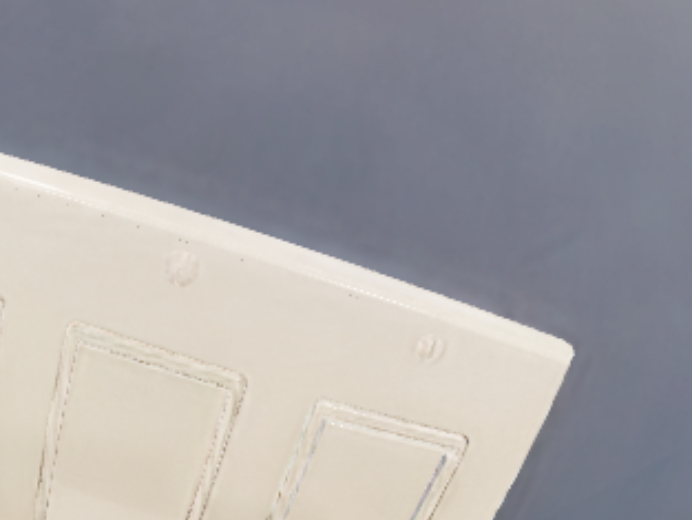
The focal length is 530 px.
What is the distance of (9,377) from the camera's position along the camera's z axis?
80 mm

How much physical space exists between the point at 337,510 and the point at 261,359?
0.034 m

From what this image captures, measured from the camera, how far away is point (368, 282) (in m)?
0.092

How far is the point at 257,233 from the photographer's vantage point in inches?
3.58

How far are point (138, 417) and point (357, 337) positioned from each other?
4.2cm

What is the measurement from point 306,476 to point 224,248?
0.045 m

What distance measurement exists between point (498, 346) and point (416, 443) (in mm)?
24

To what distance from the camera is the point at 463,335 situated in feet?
0.313

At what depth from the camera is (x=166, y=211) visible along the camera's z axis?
84 mm

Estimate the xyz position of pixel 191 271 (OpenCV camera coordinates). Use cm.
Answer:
(-2.5, 0.2, 8.4)

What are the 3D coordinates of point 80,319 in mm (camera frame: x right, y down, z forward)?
(-45, 10, 82)

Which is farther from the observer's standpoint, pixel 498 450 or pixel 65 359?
pixel 498 450

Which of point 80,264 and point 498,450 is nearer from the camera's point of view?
point 80,264

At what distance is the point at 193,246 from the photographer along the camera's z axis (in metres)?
0.084

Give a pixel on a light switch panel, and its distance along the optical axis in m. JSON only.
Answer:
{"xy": [430, 370], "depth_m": 0.095}

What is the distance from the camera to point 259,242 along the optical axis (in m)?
0.088

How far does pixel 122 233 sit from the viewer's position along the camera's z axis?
8.1 cm
